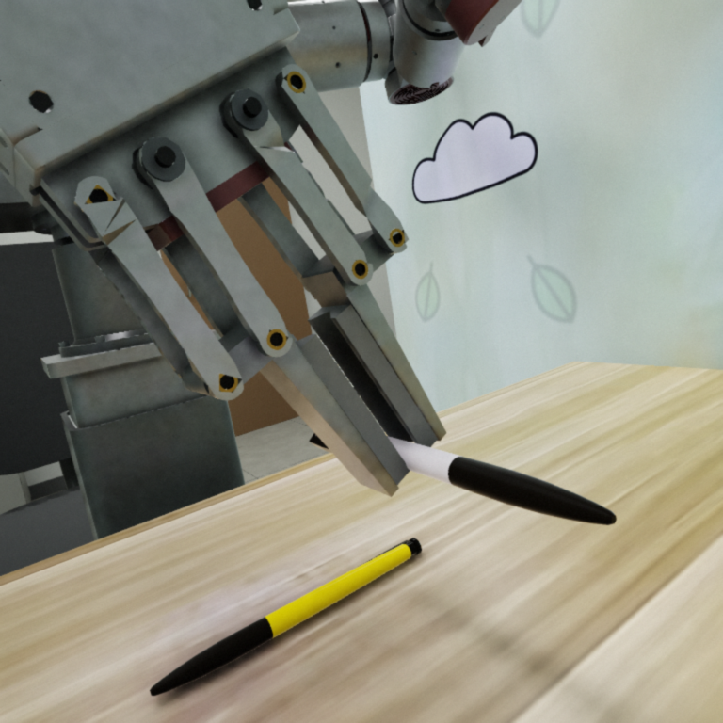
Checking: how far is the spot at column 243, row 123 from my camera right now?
0.137 m
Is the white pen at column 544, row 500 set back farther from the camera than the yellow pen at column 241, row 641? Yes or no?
no
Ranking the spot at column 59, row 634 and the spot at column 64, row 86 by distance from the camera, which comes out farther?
the spot at column 59, row 634
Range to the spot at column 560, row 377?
0.600 m
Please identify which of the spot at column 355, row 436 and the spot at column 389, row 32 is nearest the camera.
the spot at column 355, row 436
